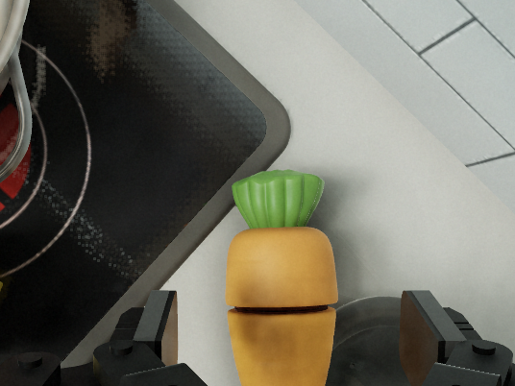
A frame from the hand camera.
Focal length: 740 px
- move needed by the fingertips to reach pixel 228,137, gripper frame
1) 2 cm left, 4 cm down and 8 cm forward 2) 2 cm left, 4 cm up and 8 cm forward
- 2
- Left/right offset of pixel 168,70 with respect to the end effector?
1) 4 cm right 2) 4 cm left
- 2
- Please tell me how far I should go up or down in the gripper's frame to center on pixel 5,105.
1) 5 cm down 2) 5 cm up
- 2
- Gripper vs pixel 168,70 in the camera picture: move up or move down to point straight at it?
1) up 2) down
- 1
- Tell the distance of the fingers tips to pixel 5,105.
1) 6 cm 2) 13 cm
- 2
